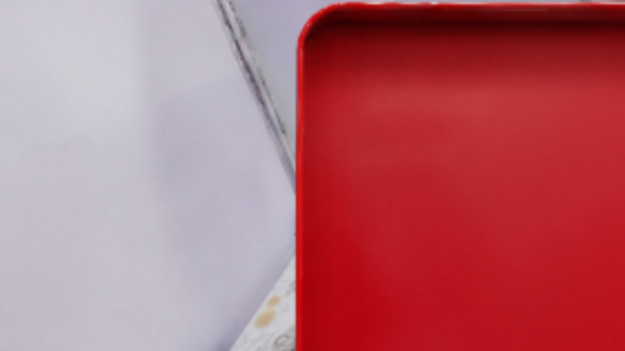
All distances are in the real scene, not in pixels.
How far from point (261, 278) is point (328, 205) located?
611 mm

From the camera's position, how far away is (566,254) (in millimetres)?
108

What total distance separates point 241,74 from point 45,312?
1.685 feet

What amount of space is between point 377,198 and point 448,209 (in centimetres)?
2.2

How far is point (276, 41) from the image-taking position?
0.725m

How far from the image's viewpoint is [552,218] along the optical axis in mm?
110

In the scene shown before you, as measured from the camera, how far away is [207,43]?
26.67 inches

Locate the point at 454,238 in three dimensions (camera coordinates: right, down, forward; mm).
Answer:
(43, 20, 109)

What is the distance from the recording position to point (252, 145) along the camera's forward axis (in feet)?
2.406

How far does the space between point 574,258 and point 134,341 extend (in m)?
0.495

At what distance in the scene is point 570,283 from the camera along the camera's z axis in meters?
0.107

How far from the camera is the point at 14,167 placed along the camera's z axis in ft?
1.272

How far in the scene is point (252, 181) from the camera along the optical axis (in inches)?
28.08

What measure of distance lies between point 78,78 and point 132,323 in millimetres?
307

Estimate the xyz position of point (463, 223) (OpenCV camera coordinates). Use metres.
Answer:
(0.046, 0.015, 0.110)

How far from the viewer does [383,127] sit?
0.113m

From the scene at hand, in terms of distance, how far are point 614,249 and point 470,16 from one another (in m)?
0.083

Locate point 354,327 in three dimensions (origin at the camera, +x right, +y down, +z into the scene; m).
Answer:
(0.013, 0.046, 0.107)
